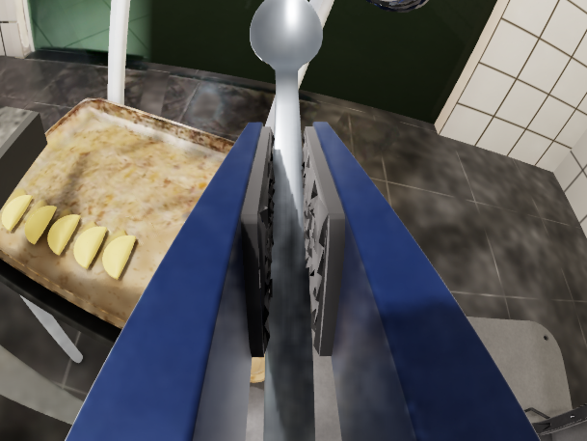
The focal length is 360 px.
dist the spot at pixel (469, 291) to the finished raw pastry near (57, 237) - 1.06m
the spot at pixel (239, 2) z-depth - 1.19m
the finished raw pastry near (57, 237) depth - 0.36m
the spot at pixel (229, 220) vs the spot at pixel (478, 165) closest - The spot at pixel (229, 220)
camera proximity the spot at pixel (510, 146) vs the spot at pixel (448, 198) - The spot at pixel (448, 198)
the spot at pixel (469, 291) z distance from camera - 1.01m
